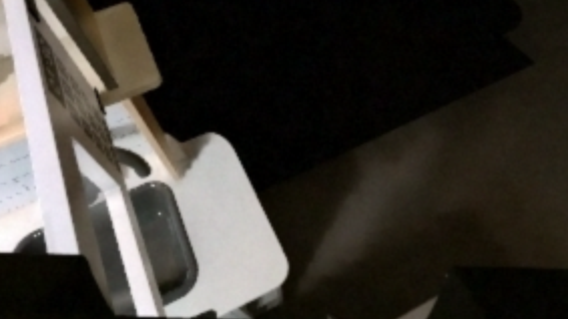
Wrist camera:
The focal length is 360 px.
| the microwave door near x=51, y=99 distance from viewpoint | 17.5 centimetres |
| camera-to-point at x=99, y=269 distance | 15.5 centimetres |
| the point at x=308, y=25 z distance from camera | 145.6 centimetres |
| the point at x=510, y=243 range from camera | 107.8 centimetres |
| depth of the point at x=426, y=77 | 133.0 centimetres |
